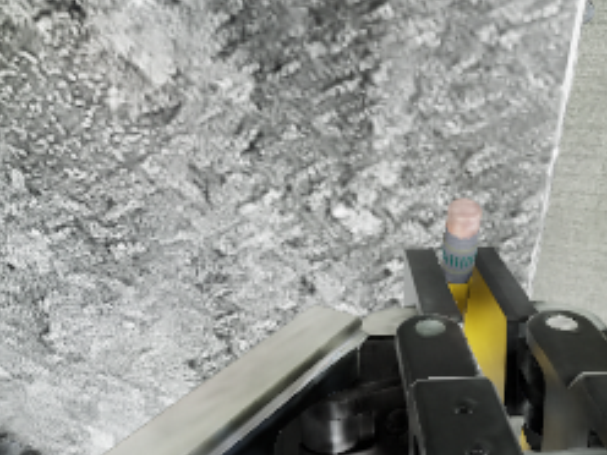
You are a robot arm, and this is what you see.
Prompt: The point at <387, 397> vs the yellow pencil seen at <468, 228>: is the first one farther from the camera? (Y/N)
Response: N

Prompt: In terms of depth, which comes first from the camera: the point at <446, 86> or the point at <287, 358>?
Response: the point at <287, 358>

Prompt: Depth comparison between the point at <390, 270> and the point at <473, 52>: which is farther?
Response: the point at <390, 270>

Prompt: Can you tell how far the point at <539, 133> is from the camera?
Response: 8.5 in

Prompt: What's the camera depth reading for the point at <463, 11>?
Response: 7.9 in

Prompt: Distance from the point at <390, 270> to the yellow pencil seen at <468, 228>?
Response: 4.6 in

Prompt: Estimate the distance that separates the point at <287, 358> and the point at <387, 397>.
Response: 0.8 in

